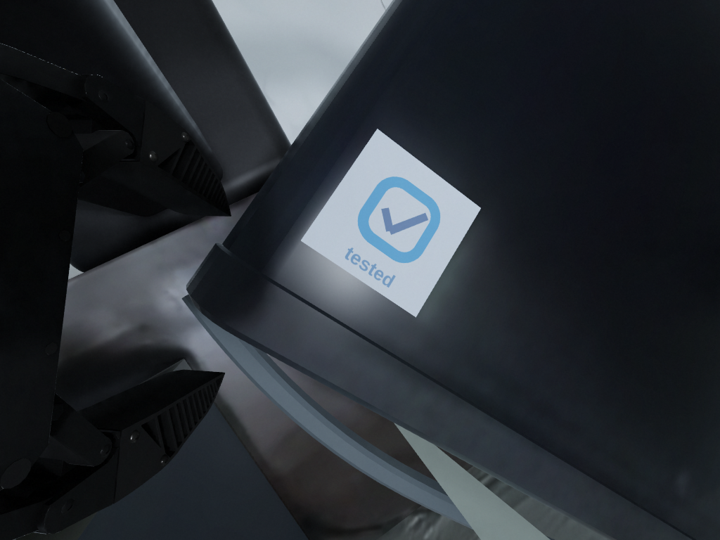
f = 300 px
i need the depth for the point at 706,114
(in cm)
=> Around 15.2 centimetres.
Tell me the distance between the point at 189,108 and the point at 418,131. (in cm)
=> ~62.1 centimetres
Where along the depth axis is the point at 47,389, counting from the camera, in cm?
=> Close to 6.4 centimetres.
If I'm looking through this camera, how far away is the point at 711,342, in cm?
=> About 16.2 centimetres.
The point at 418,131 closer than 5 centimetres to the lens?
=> No
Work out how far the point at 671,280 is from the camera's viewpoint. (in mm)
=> 152 millimetres.
